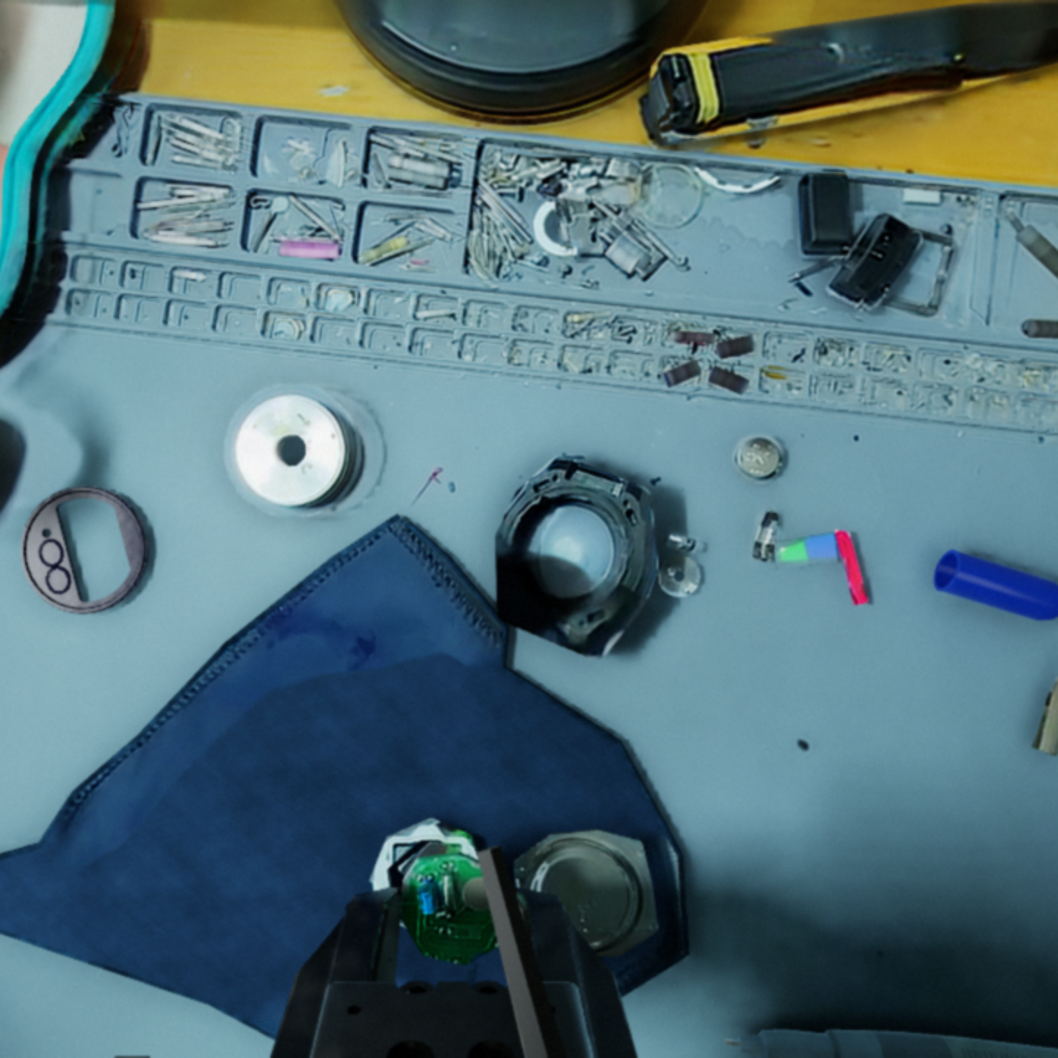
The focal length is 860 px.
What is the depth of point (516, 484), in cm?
23.0
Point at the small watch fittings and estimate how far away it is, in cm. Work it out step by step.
Location: (554, 182)
Edge pixels: (499, 173), (642, 183)
Size in the image = sqrt((642 - 499)^2 + (183 - 173)^2) = 143 px
True size ≈ 3.7 cm
Depth = focal length * true size / size in the image = 860 * 3.7 / 143 = 22.3 cm
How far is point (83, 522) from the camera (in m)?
0.233
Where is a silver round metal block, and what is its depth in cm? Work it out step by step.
Location: (303, 418)
Edge pixels: (224, 450), (361, 450)
Size in the image = 361 - 224 = 137 px
True size ≈ 3.5 cm
Depth = focal length * true size / size in the image = 860 * 3.5 / 137 = 22.0 cm
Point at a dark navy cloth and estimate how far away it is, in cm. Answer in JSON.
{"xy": [366, 728], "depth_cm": 22.5}
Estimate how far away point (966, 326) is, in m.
0.223
